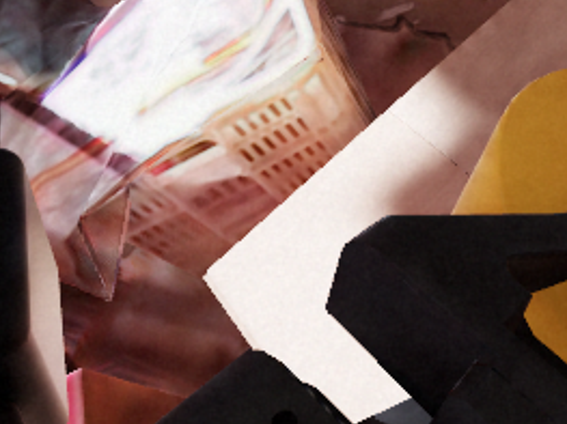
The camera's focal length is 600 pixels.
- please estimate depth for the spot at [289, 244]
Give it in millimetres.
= 324
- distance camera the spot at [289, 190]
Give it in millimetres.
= 803
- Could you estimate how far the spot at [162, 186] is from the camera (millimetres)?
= 750
